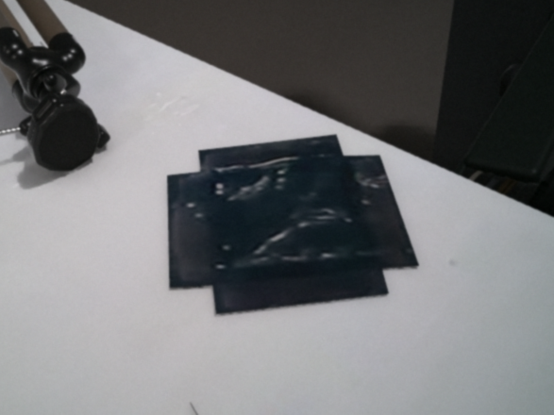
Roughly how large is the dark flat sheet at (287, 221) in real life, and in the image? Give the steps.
Physical span ≈ 15.1 cm
Edge pixels: (168, 236), (399, 209)
Apparent span = √((399 - 168)² + (236 - 209)²) = 233 px
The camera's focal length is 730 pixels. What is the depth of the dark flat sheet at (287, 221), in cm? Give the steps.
Distance from the camera = focal length × physical span / apparent span = 730 × 15.1 / 233 = 47.3 cm
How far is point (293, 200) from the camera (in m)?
0.49
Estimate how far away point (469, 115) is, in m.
1.12
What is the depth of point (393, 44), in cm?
186.9
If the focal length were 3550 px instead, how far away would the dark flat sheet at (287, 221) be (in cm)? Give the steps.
Distance from the camera = focal length × physical span / apparent span = 3550 × 15.1 / 233 = 230.1 cm
